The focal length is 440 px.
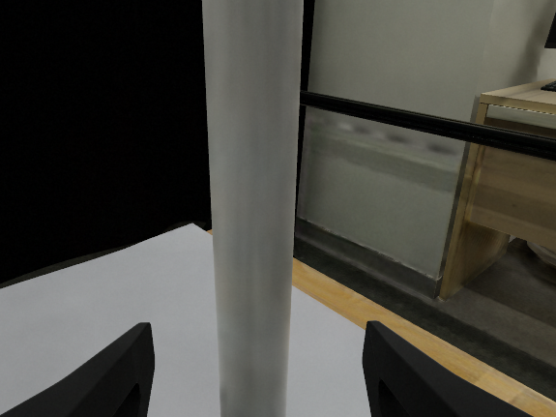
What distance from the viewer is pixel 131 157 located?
1777 mm

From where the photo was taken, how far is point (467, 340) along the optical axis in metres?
1.407

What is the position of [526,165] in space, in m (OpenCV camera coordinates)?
(0.743, -0.127, 1.321)

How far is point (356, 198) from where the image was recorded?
5.775ft

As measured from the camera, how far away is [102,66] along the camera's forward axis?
1.616 meters

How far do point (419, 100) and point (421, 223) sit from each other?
430 millimetres

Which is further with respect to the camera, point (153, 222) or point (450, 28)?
point (153, 222)

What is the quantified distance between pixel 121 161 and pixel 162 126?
0.778ft

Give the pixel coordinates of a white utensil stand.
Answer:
(244, 30)

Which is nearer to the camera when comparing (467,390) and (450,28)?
(467,390)

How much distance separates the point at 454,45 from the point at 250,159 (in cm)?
143.0

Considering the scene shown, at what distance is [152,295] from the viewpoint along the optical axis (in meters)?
0.567

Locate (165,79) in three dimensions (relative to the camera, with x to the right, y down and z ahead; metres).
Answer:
(-0.465, -0.533, 1.820)

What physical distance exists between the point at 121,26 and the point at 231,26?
172.8cm

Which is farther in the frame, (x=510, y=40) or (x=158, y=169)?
(x=158, y=169)

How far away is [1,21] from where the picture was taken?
1.389 m

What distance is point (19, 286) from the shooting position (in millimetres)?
576

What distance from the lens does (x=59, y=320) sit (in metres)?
0.516
